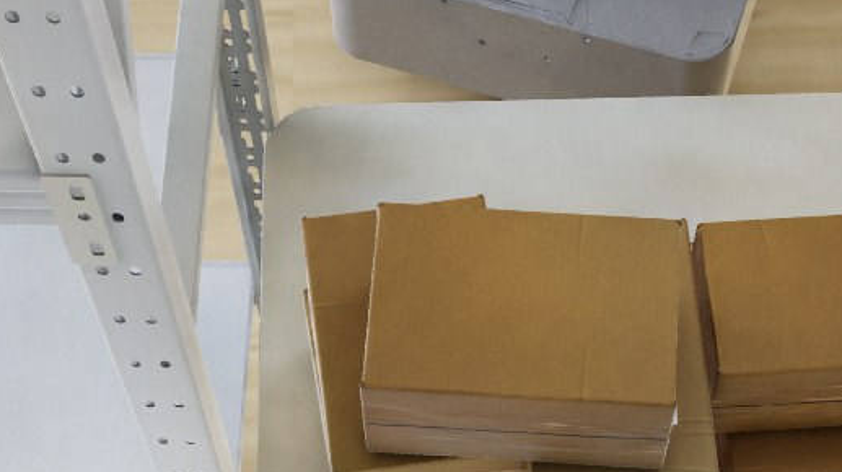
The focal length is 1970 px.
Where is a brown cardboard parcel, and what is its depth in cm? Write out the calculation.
Position in the image: (583, 339)
Opposite edges: (368, 326), (675, 344)
Size in pixels = sqrt((675 - 368)^2 + (344 - 326)^2) = 308 px
True size: about 18.9 cm
Depth = focal length * true size / size in pixels = 1970 * 18.9 / 308 = 120.9 cm
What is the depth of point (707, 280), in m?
1.346
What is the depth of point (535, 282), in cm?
122.9
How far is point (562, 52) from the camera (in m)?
2.313
